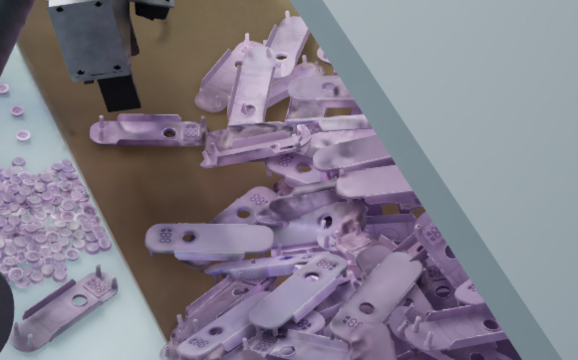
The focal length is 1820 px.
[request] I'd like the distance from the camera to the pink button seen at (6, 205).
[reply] 140 cm
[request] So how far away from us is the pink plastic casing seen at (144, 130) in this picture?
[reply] 146 cm
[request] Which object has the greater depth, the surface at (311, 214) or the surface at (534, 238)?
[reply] the surface at (311, 214)
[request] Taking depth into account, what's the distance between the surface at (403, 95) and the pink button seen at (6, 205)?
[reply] 91 cm
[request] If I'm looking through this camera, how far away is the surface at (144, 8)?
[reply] 135 cm
